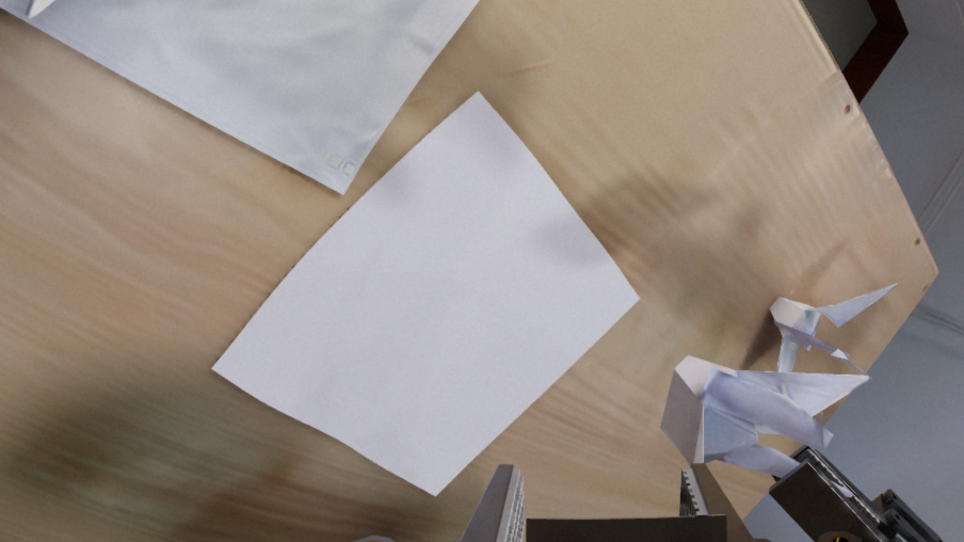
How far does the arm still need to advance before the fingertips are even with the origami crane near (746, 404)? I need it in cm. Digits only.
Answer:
8.0
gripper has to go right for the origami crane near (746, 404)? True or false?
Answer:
true
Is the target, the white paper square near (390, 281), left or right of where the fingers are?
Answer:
left
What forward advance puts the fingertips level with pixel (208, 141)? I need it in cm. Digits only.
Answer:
8.7
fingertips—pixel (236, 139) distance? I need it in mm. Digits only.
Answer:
225
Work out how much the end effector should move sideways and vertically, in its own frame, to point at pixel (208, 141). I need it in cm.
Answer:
left: 17.8, then up: 11.8
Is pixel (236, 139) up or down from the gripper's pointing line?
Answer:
up
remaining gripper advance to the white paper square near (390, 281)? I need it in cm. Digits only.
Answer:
16.6
